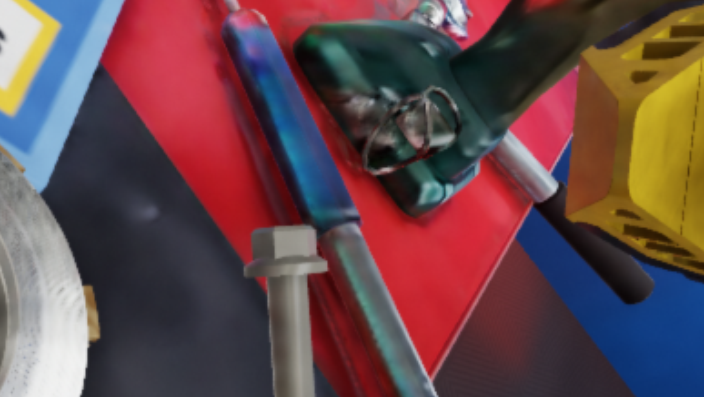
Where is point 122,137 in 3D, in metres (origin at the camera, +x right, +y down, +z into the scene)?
(-0.078, -0.021, 0.235)

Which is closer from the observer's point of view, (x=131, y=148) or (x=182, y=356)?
(x=182, y=356)

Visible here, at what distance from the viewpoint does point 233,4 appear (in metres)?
0.319

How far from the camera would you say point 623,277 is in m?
0.497

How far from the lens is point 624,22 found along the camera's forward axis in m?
0.312

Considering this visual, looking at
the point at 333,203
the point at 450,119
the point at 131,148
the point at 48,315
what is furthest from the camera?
the point at 450,119

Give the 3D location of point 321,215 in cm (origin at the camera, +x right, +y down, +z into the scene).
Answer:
(-1.2, 0.7, 27.3)

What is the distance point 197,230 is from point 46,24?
8.5cm

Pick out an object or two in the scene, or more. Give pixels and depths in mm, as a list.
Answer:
- long silver bolt (286, 305): 94 mm
- blue handled screwdriver (259, 44): 300 mm

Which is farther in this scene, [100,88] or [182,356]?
[100,88]

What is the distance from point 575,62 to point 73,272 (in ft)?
0.816

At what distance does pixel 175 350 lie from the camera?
0.205 metres

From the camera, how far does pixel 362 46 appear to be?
342 millimetres

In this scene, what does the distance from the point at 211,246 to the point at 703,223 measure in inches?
6.16

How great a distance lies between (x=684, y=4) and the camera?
15.4 centimetres

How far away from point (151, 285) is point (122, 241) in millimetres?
16

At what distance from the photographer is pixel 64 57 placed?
22.6cm

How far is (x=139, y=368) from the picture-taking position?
193 mm
